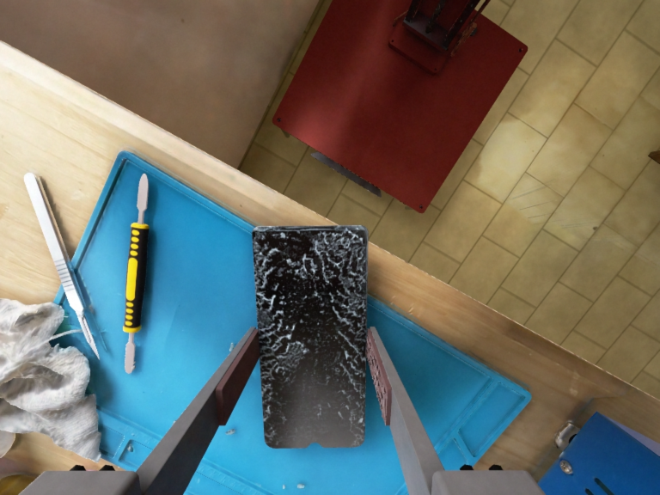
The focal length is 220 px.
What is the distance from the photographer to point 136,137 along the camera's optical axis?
0.156 metres

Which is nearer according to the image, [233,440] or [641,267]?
[233,440]

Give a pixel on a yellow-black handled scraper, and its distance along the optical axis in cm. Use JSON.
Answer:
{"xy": [141, 254], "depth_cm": 15.8}

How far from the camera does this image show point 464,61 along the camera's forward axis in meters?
0.663

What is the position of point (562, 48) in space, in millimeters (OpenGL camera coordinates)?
(921, 788, -885)

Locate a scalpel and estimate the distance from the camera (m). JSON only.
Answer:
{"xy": [33, 191], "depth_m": 0.158}

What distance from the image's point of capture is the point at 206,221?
16.1 cm

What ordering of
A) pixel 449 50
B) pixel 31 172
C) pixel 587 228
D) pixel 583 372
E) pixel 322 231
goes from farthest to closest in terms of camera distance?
pixel 587 228, pixel 449 50, pixel 583 372, pixel 31 172, pixel 322 231

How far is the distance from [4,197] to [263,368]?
22.5 cm

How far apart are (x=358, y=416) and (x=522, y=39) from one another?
1.395m

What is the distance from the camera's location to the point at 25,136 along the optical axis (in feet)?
0.512

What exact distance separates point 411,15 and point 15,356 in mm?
908

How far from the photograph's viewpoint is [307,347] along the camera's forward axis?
0.151 meters

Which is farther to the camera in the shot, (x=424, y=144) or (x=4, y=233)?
(x=424, y=144)

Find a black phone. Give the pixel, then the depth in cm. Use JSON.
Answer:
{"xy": [320, 295], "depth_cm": 14.6}

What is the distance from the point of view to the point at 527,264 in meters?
1.017

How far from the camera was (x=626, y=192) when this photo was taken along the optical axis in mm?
966

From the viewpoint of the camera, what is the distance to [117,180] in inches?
6.18

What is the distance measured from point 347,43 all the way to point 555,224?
3.675ft

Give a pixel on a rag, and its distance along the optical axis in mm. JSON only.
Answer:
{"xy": [56, 412], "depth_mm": 170}

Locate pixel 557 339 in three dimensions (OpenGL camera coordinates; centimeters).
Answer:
(108.9, -44.3, -107.1)
